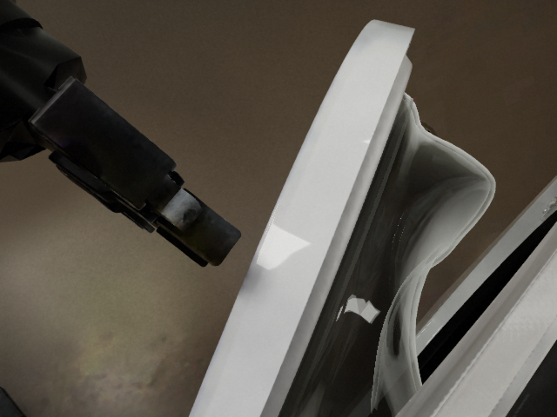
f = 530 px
From the spot at (145, 358), how far is the spot at (544, 122) (mm)?
Answer:
Around 1171 mm
Which sits in front relative to the camera, the spot at (135, 334) or the spot at (544, 122)?
Answer:
The spot at (135, 334)
Check whether the distance from the camera to the spot at (273, 176) exceeds 600 mm.
Answer:
Yes
Pick the farther one: the spot at (267, 301) or the spot at (4, 82).
Answer:
The spot at (267, 301)
What's the depth of the spot at (145, 358) in this frame (mm)?
Answer:
Around 1037 mm
Is the spot at (51, 187) less than 900 mm from the camera?
Answer:
No
